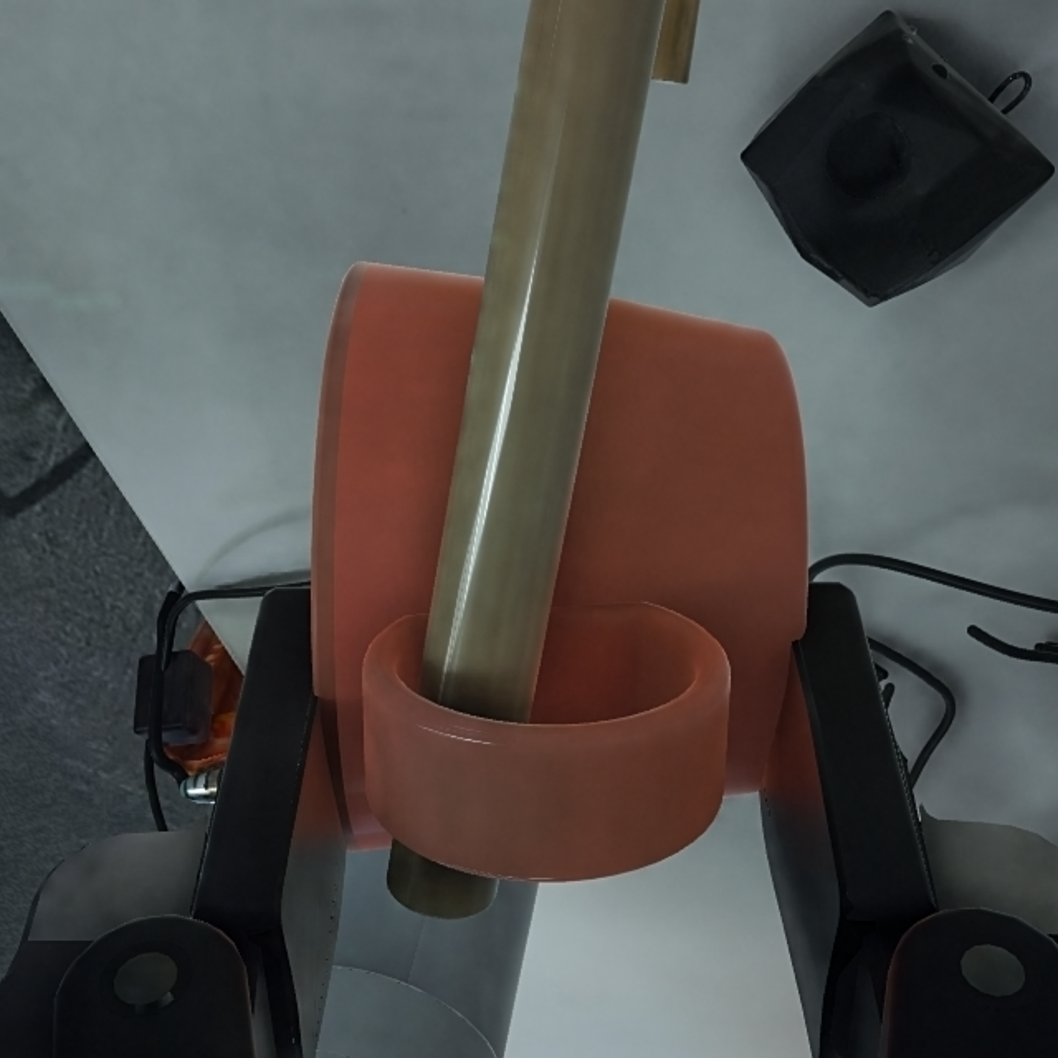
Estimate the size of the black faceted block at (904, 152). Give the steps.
Physical span ≈ 6.0 cm
Endpoints: (799, 254), (973, 86)
Span in pixels = √((973 - 799)² + (254 - 86)²) = 242 px
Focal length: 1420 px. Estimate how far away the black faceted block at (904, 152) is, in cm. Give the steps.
Distance from the camera = focal length × physical span / span in pixels = 1420 × 6.0 / 242 = 35.2 cm
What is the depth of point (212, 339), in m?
0.491
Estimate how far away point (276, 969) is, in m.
0.100
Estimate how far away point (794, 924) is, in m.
0.115
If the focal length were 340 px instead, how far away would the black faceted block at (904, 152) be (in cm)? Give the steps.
Distance from the camera = focal length × physical span / span in pixels = 340 × 6.0 / 242 = 8.4 cm
